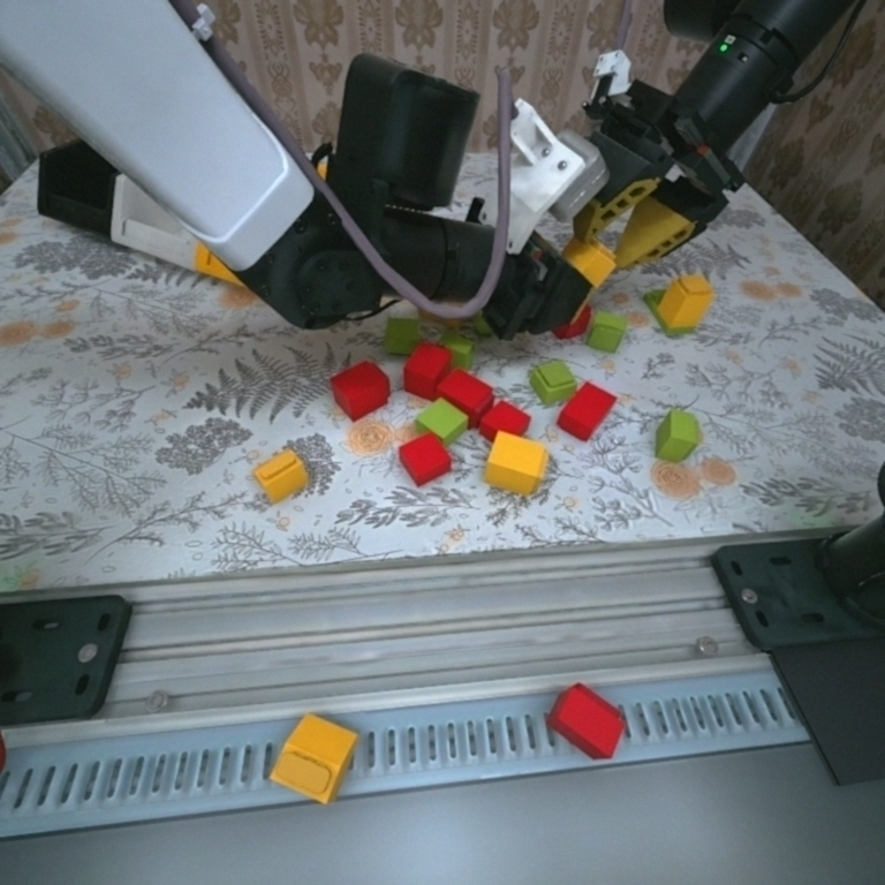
Determine whether the small green toy brick at (679, 438) is wider than 2 cm. -> yes
Ignore everything else; how wide is the long red toy brick at (580, 421)? Tell me briefly. -> Somewhere near 3.4 cm.
Give the depth of the small green toy brick at (679, 438) relative to the camera. Tell me briefly. -> Around 36.3 cm.
Estimate the distance between the camera and the long red toy brick at (580, 421). Tell me briefly. -> Looks like 38.0 cm.
